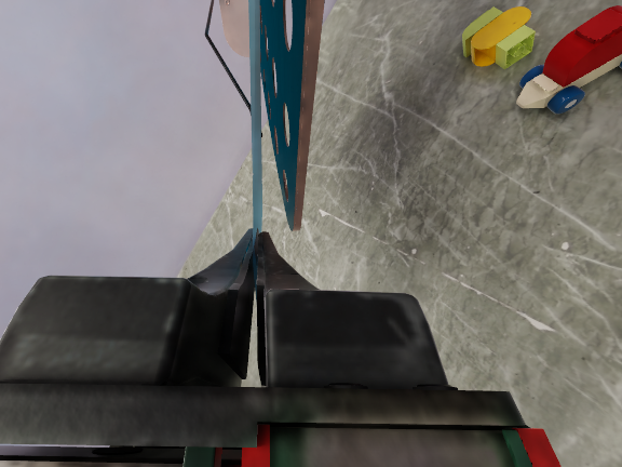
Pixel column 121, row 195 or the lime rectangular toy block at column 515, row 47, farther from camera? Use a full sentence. Of the two, pixel column 121, row 195 and the lime rectangular toy block at column 515, row 47, the farther is pixel column 121, row 195.
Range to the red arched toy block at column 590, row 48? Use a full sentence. Seen from the camera, the red arched toy block at column 590, row 48 lies at a depth of 309 millimeters.
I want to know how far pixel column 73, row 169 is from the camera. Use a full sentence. Judging by eye, pixel column 73, row 169 is 410 millimeters from the camera.
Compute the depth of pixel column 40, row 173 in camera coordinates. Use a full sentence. The image puts pixel column 40, row 173 at a depth of 378 millimeters.
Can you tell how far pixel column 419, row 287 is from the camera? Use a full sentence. The range from the camera to pixel column 419, row 287 is 377 millimeters.
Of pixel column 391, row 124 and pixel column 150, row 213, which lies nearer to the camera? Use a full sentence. Of pixel column 391, row 124 and pixel column 150, row 213, the lower depth value goes to pixel column 391, row 124.
